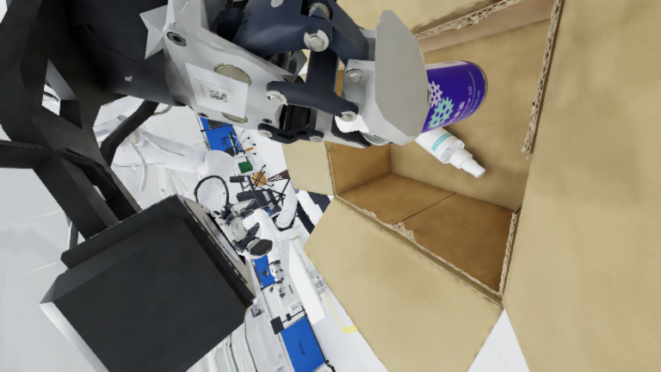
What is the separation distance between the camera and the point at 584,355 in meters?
0.10

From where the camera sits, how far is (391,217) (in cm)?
33.5

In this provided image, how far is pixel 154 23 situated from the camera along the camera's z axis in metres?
0.08

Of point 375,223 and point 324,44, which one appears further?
point 375,223

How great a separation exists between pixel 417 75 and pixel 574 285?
0.13 metres

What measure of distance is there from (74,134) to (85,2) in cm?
4.3

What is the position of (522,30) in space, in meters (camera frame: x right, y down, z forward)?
(0.208, -0.169, 0.239)

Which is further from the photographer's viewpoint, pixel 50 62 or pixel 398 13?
pixel 398 13

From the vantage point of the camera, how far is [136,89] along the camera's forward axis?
0.09 metres

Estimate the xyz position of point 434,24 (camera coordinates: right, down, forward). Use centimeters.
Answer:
(8.4, -13.1, 17.8)

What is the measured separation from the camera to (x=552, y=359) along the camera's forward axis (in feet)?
0.40

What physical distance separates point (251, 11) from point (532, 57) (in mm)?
302

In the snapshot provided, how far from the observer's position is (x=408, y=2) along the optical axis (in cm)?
16.7

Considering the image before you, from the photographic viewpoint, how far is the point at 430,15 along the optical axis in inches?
6.42

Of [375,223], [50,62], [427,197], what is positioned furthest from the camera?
[427,197]

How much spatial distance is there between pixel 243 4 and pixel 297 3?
1.32 inches

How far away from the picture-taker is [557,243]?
0.386ft
